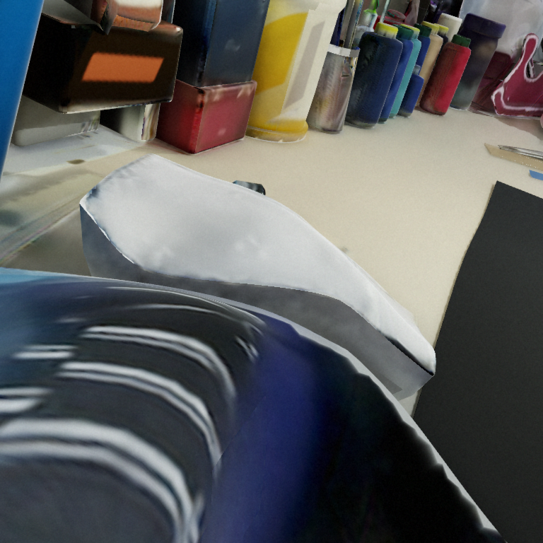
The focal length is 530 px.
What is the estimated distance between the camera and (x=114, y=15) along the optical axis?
30.5 centimetres

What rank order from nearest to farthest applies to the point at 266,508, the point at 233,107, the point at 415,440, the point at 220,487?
the point at 220,487
the point at 266,508
the point at 415,440
the point at 233,107

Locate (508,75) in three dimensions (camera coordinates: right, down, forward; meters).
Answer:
(0.403, -0.333, 0.892)

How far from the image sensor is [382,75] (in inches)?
23.81

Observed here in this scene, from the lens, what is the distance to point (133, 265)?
20.9 cm

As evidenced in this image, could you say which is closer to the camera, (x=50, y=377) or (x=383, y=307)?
(x=50, y=377)

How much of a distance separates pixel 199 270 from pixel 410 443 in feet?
0.34

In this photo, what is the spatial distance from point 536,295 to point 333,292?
0.23m

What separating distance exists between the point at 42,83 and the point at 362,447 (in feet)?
0.91

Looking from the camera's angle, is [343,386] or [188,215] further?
[188,215]

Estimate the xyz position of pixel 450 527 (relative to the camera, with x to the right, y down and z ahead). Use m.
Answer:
(0.058, 0.083, 0.170)

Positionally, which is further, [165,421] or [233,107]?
[233,107]

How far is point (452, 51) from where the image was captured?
2.504ft

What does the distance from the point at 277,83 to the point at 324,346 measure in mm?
347

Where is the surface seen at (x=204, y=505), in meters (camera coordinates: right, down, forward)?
(-0.014, 0.049, 0.110)

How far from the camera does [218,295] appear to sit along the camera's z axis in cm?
21.8

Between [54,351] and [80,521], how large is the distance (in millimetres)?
50

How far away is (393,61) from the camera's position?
0.60 meters

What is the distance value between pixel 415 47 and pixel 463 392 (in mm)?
539

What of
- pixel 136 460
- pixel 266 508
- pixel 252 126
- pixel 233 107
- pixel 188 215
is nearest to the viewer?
pixel 136 460

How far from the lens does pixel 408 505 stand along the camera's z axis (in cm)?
17.0

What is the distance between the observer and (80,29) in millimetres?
297

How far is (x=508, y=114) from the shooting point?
0.95 m
